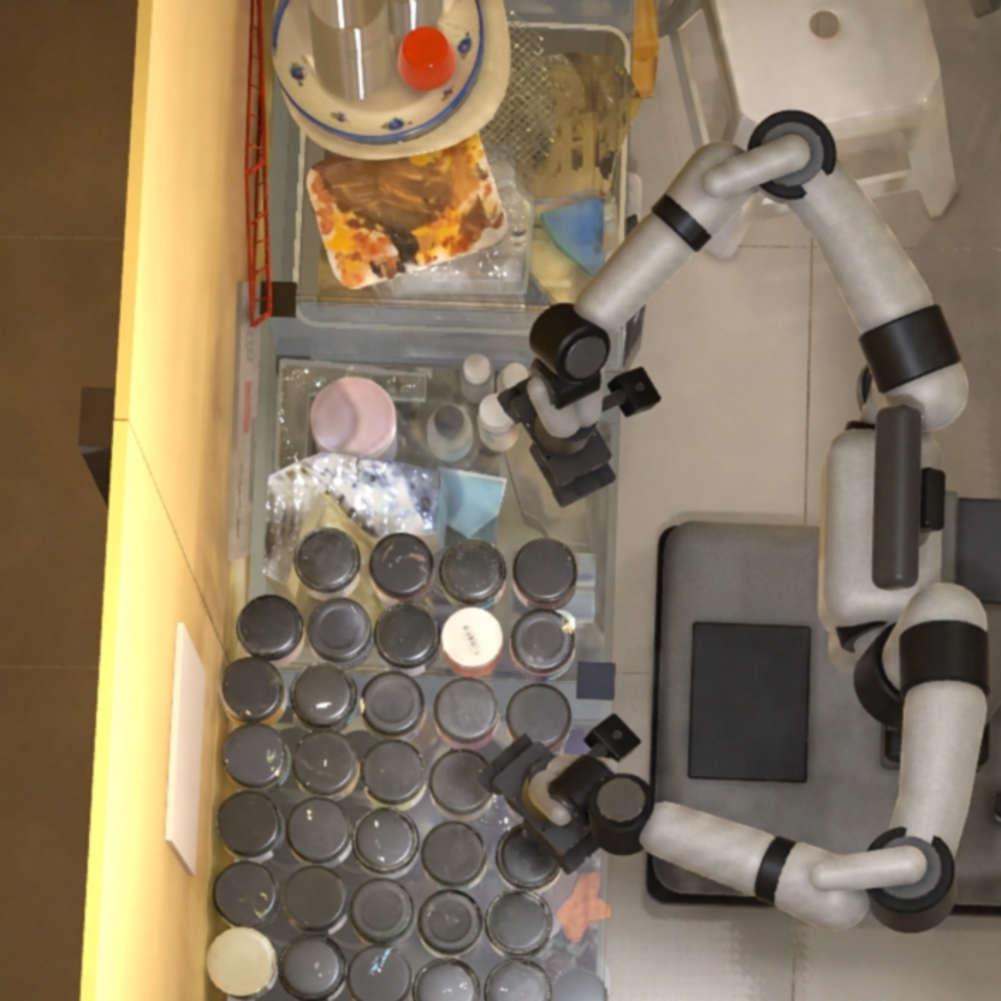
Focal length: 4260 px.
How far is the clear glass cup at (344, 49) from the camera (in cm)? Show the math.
Real size ≈ 8.1 cm
Endpoints: (313, 51), (389, 47)
Size in the image = √((389 - 313)² + (51 - 47)²) = 76 px
Depth = focal length × real size / size in the image = 4260 × 8.1 / 76 = 454.0 cm
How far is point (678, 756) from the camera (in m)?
5.331
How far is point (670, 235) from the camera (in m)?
4.163
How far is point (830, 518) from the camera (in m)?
4.231
